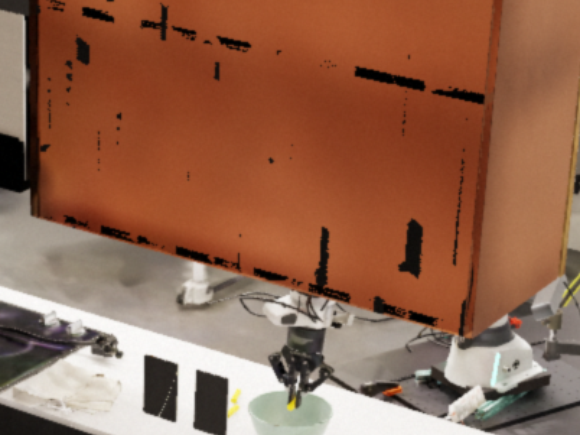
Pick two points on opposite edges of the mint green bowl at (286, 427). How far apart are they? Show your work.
Real size: about 14.7 cm
Edges: (252, 424), (328, 424)
Apparent size = 328 - 252 = 76 px
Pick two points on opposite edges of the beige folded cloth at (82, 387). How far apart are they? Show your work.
Real size: about 18.2 cm
Edges: (30, 377), (117, 395)
Apparent size = sqrt((117 - 30)^2 + (395 - 377)^2) = 89 px
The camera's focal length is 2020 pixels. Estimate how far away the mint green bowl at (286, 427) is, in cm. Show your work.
Distance from the camera = focal length * real size / apparent size = 2020 * 14.7 / 76 = 390.7 cm
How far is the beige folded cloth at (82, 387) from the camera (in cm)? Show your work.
Distance from the camera = focal length * real size / apparent size = 2020 * 18.2 / 89 = 413.1 cm
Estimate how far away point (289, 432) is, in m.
3.837
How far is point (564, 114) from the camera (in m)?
3.337
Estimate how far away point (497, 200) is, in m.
3.182
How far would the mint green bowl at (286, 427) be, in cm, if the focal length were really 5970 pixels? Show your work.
Distance from the camera = focal length * real size / apparent size = 5970 * 14.7 / 76 = 1154.7 cm
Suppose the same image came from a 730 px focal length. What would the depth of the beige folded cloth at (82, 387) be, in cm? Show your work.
Distance from the camera = focal length * real size / apparent size = 730 * 18.2 / 89 = 149.3 cm
